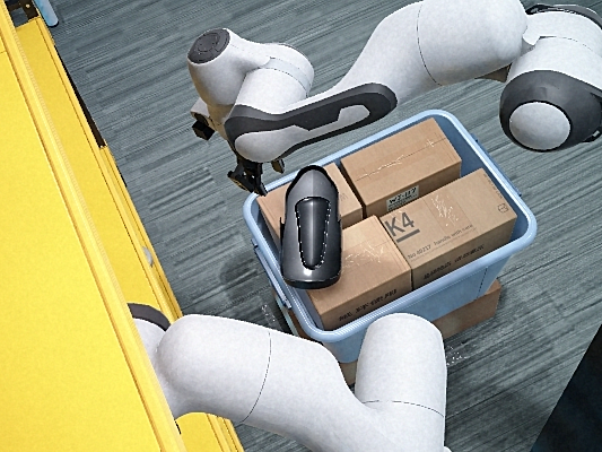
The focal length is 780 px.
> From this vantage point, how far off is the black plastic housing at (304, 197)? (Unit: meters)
1.86
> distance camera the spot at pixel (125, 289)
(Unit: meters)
1.52
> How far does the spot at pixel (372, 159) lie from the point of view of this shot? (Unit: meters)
1.90
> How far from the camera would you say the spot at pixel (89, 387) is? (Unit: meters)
0.65
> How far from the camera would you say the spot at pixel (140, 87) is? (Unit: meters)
2.82
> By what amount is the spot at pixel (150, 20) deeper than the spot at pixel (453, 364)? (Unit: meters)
0.82
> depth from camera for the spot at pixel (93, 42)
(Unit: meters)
2.96
